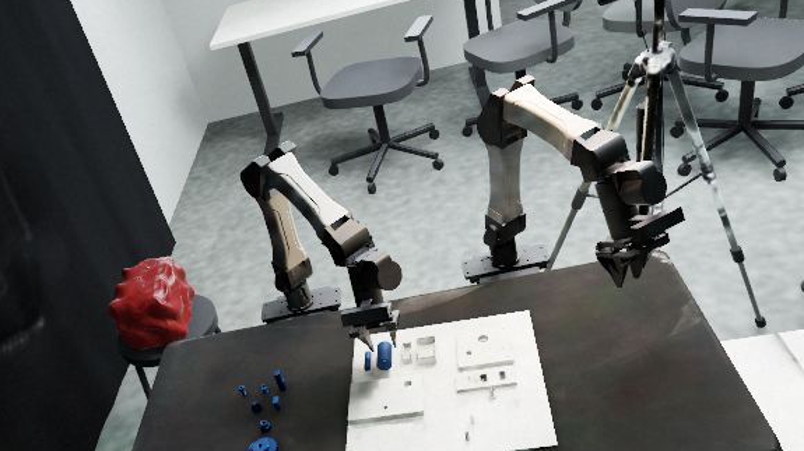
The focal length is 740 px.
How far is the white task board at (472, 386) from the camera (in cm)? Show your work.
Real span ≈ 38.1 cm
Endpoints: (349, 402), (543, 378)
Span in pixels = √((543 - 349)² + (402 - 378)²) = 195 px
Depth = focal length × real span / span in pixels = 740 × 38.1 / 195 = 144.6 cm
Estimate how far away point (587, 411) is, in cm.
133.9
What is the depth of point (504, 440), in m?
1.324
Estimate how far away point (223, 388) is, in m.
1.636
